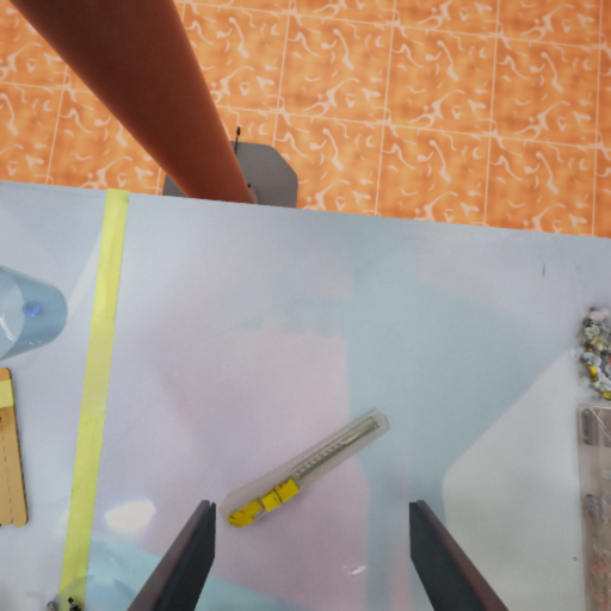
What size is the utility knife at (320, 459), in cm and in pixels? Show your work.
True size ≈ 13.4 cm
Edges: (222, 518), (387, 420)
Size in pixels = sqrt((387 - 222)^2 + (518 - 420)^2) = 192 px
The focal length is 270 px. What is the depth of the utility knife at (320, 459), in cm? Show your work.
Distance from the camera = focal length * true size / size in pixels = 270 * 13.4 / 192 = 18.8 cm
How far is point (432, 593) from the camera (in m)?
0.09
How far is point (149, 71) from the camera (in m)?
0.37
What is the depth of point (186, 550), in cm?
8.7
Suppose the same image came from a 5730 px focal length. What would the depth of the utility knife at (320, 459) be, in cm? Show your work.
Distance from the camera = focal length * true size / size in pixels = 5730 * 13.4 / 192 = 399.9 cm
